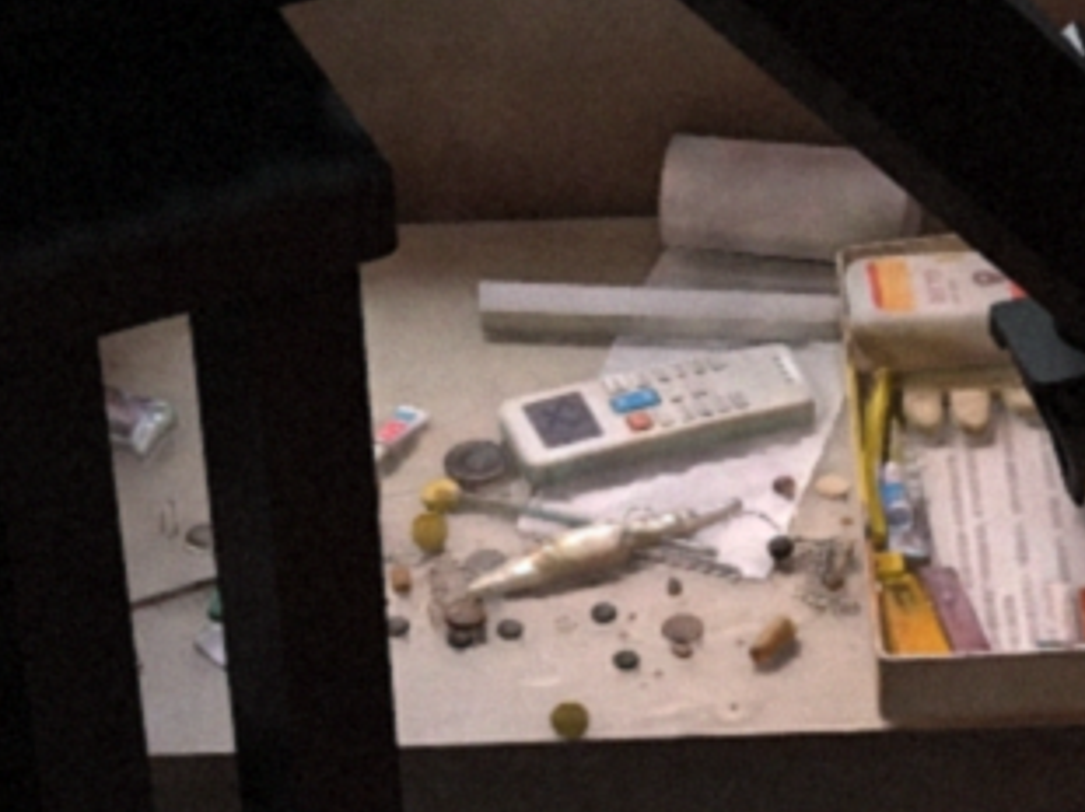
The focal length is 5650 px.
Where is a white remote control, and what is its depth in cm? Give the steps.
Location: (628, 400)
Endpoints: (510, 447), (804, 377)
Apparent size = sqrt((804 - 510)^2 + (447 - 377)^2) = 302 px
True size: about 15.0 cm
Depth = focal length * true size / apparent size = 5650 * 15.0 / 302 = 280.6 cm
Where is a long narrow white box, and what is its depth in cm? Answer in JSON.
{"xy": [673, 320], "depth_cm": 278.2}
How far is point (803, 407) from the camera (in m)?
2.730
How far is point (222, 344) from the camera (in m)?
1.961
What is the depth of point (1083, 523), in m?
2.684
